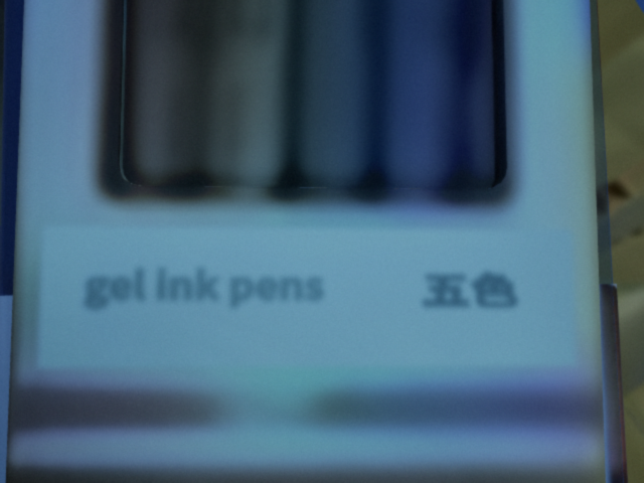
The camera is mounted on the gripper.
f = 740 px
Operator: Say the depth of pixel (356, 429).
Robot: roughly 4 inches
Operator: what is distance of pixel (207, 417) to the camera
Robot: roughly 4 inches
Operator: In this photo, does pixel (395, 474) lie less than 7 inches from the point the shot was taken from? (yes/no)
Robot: yes
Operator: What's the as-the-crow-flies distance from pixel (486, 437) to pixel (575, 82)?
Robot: roughly 2 inches
